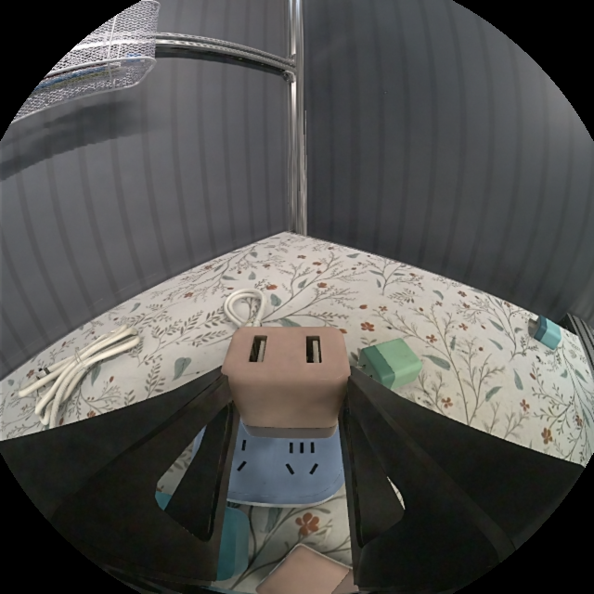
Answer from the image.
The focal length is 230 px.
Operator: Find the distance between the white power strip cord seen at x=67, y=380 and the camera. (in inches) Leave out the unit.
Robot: 5.7
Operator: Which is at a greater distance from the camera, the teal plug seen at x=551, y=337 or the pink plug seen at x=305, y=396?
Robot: teal plug
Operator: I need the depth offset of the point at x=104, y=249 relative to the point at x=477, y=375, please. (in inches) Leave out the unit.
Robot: 4.3
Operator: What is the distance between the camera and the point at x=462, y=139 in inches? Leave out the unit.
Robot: 10.9
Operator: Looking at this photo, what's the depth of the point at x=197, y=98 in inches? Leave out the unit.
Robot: 11.4
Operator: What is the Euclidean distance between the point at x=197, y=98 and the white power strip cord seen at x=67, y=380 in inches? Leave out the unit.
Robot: 19.1
